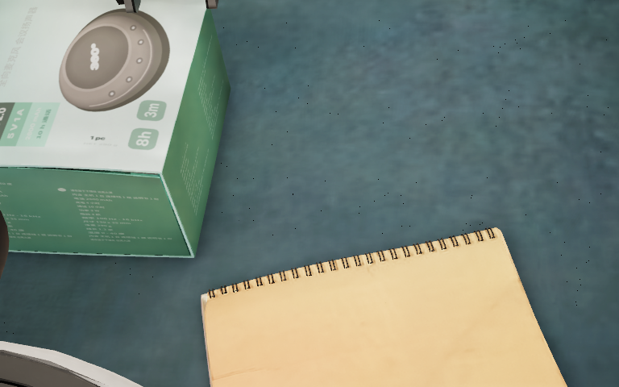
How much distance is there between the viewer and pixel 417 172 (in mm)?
704

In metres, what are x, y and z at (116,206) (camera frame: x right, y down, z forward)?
(-0.126, 0.009, 0.631)

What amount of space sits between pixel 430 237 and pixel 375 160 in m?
0.08

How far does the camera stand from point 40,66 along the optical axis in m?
0.66

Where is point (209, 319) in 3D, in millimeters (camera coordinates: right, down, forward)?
(-65, 82, 630)

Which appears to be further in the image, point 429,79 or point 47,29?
point 429,79

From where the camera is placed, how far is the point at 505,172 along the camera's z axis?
0.70m

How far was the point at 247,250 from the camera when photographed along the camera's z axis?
0.67 m

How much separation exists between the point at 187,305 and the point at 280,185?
11.6 cm

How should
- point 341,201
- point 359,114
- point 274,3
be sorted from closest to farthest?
point 341,201
point 359,114
point 274,3

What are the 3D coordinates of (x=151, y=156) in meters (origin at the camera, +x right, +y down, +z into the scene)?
(-0.099, -0.023, 0.605)

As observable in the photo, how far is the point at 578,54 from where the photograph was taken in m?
0.77

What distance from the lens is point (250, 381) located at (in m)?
0.60

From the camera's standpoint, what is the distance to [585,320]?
616 millimetres

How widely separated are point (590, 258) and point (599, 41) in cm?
21.4

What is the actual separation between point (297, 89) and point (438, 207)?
16.0cm

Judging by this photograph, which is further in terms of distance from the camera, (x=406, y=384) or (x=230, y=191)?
(x=230, y=191)

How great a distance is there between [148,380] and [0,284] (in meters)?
0.14

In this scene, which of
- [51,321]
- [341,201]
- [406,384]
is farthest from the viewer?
[341,201]

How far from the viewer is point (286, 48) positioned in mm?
798

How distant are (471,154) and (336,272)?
5.80 inches

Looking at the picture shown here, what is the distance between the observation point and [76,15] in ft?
2.27

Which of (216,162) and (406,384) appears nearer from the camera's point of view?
(406,384)
